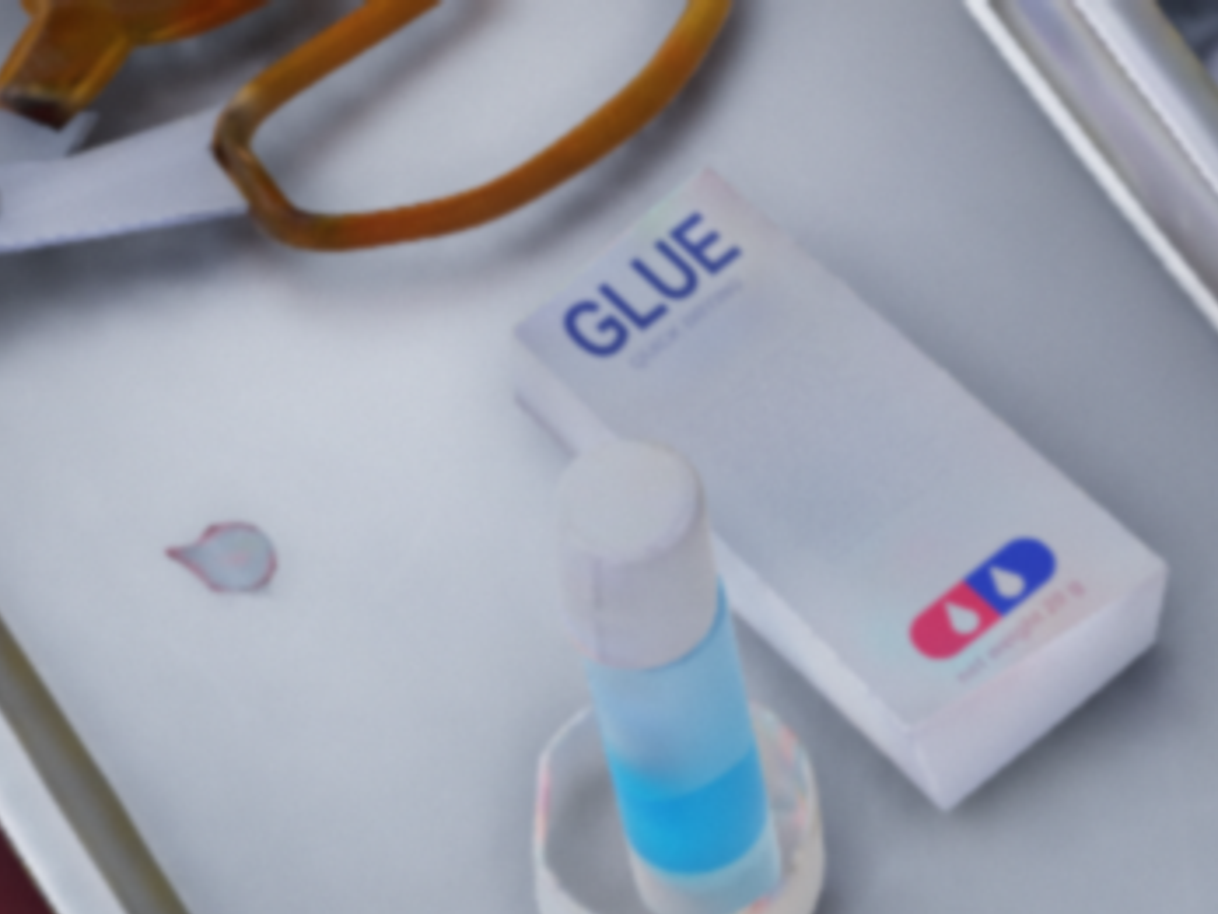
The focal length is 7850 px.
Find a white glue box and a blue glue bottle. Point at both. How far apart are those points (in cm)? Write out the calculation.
White glue box: pixel (988, 558), depth: about 117.4 cm
Blue glue bottle: pixel (694, 719), depth: about 111.6 cm
Offset across the image: about 4.9 cm
Depth offset = 117.4 - 111.6 = 5.8 cm
Straight-line distance = sqrt(offset across the image^2 + depth offset^2) = sqrt(4.9^2 + 5.8^2) = 7.6 cm
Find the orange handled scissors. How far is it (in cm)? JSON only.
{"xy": [110, 190], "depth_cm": 122.0}
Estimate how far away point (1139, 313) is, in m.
1.218
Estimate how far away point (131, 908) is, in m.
1.161
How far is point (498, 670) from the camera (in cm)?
119.5
